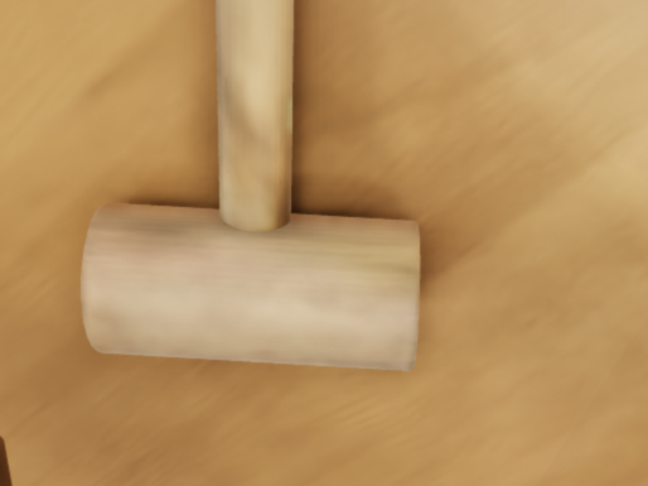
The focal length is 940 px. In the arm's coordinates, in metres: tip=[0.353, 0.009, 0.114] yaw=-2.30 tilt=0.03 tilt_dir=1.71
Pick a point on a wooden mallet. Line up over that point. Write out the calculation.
Wooden mallet: pixel (327, 268)
Where the gripper would land: (375, 255)
Error right in the picture ≈ -0.009 m
Error up in the picture ≈ -0.002 m
Picture right, in the arm's axes = (cos(yaw), sin(yaw)) = (cos(-2.30), sin(-2.30)) = (-0.666, -0.746)
Picture up, in the arm's axes = (-sin(yaw), cos(yaw)) = (0.746, -0.666)
Move = error right × picture right + error up × picture up = -0.009 × (-0.666, -0.746) + (-0.002) × (0.746, -0.666) = (0.005, 0.008) m
Target = tip + move = (0.353, 0.009) + (0.005, 0.008) = (0.358, 0.017) m
Distance to move = √(0.005² + 0.008²) = 0.009 m
Already lined up (within 0.02 m)? 0.009 < 0.02, so yes
